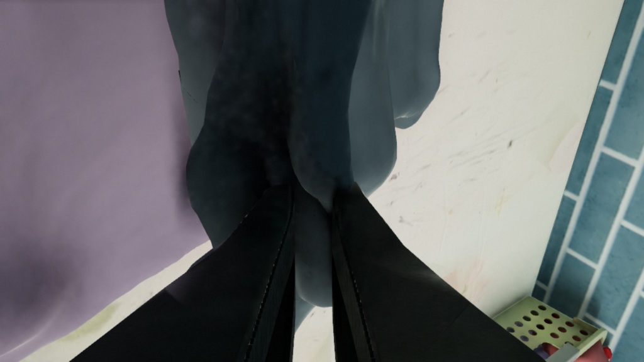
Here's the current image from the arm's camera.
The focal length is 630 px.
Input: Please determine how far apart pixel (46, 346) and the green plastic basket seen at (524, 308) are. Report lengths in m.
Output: 0.497 m
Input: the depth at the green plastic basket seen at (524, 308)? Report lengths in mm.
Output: 640 mm
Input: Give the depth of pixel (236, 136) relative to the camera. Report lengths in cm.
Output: 11.1 cm
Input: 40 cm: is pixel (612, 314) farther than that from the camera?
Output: Yep
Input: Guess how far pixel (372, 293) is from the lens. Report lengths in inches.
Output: 2.8 in
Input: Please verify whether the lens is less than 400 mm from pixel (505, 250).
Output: Nope
